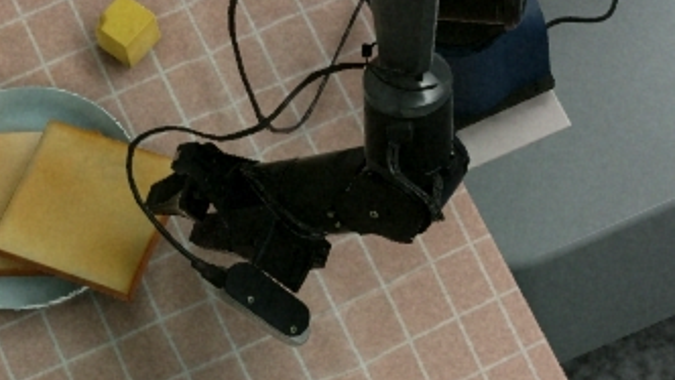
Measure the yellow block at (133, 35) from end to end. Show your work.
True span ≈ 4.5 cm
Edge pixels: (104, 12), (150, 48)
Span in pixels = √((150 - 104)² + (48 - 12)²) = 58 px
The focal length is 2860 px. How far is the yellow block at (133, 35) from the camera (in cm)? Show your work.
Distance = focal length · true span / span in pixels = 2860 · 4.5 / 58 = 221.9 cm
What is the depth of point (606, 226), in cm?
248.9
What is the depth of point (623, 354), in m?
2.81
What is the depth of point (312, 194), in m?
1.91
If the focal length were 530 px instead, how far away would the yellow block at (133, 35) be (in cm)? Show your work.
Distance = focal length · true span / span in pixels = 530 · 4.5 / 58 = 41.1 cm
